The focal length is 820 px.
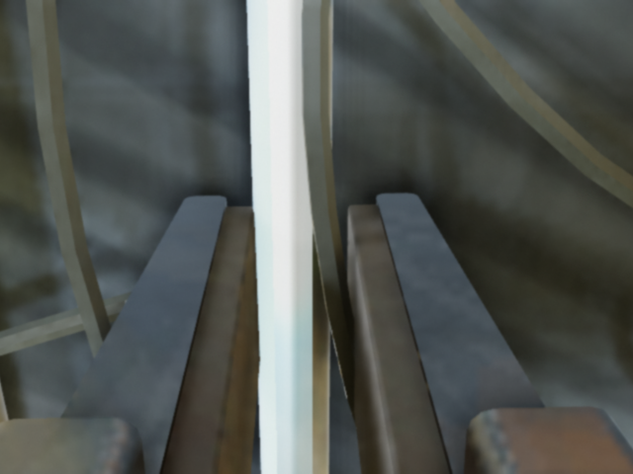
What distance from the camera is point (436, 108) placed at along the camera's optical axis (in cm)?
9.2

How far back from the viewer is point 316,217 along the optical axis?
0.075 metres

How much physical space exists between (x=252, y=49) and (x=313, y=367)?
0.034 metres

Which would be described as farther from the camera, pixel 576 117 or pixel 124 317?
pixel 576 117

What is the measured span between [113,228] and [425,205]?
0.037 m

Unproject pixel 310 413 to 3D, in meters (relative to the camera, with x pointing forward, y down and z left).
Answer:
(0.090, 0.019, 0.001)

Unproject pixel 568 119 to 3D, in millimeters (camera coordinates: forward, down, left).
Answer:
(93, -13, -29)

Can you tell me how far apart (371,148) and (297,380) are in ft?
0.090

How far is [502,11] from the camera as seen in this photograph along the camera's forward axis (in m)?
0.088

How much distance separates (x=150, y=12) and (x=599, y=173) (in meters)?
0.049

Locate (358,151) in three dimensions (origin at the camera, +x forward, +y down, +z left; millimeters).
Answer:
(94, -10, -5)

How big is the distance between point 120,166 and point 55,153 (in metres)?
0.019

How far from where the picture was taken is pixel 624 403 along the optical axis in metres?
0.108

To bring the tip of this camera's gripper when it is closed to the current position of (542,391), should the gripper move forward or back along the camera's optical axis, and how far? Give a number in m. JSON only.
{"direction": "forward", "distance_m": 0.018}

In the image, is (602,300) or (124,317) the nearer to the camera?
(124,317)

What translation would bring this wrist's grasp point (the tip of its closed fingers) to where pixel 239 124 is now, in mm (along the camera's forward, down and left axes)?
(3, -17, 7)

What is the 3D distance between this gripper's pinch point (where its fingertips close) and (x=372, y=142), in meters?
0.018

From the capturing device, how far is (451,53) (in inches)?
3.55

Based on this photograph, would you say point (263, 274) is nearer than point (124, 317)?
No

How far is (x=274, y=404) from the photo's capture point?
0.090 m

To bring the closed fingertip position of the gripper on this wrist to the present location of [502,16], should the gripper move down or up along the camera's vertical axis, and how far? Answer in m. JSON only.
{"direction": "up", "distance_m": 0.028}

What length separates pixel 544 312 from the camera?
10.3 centimetres

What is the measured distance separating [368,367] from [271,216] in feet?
0.079

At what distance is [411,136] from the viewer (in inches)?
3.69

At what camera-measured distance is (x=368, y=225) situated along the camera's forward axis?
80 millimetres
